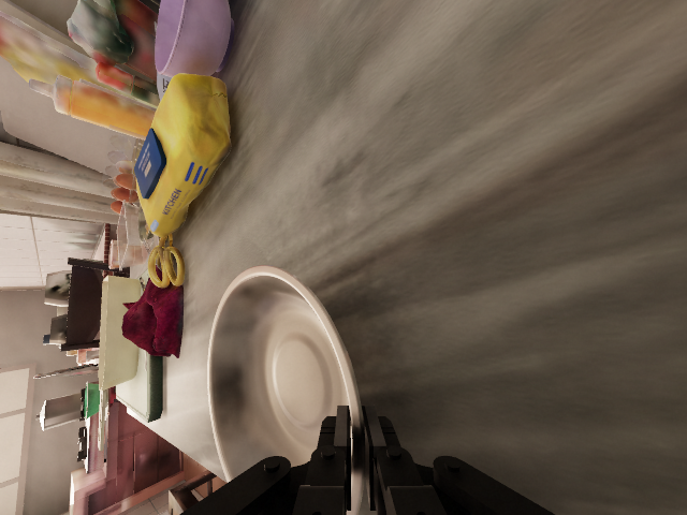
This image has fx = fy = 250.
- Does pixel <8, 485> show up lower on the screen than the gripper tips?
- Yes.
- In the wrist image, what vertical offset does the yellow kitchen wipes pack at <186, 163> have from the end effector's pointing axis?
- Up 22.9 centimeters.
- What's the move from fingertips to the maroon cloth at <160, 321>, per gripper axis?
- Left 30.8 centimeters, up 1.6 centimeters, forward 29.5 centimeters.
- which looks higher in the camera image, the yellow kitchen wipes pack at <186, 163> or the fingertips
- The yellow kitchen wipes pack at <186, 163>.
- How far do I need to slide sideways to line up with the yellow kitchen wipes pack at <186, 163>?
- Left 20.8 centimeters.
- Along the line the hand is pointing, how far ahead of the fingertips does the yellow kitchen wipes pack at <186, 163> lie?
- Around 17.5 centimeters.
